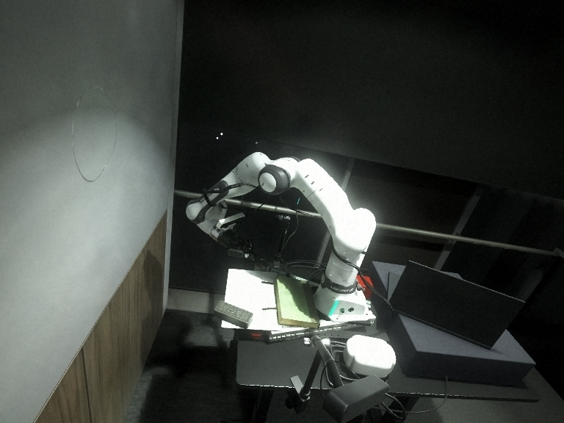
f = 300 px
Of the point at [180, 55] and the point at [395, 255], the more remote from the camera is the point at [395, 255].
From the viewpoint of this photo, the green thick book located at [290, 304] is 1.07 m away.
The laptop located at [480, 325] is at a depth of 1.00 m.
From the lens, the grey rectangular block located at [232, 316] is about 0.98 m away.
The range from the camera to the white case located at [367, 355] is 0.94 m.
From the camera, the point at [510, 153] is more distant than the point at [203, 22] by 0.41 m.
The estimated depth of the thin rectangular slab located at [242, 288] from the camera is 1.14 m.
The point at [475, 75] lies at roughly 1.65 m from the camera.
